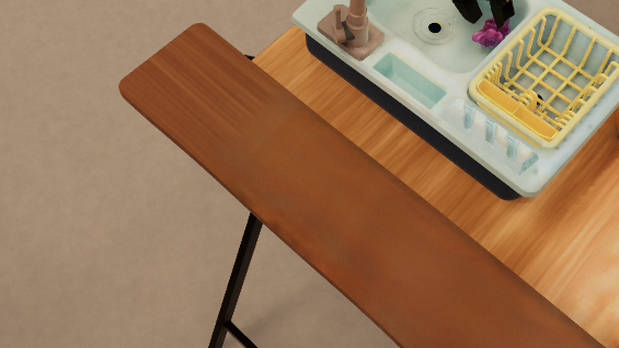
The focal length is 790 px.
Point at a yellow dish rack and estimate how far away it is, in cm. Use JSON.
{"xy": [530, 128], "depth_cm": 92.9}
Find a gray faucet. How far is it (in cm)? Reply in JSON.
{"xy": [357, 35], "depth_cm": 96.8}
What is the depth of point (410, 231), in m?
0.854
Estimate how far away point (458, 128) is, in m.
0.935
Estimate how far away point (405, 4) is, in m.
1.114
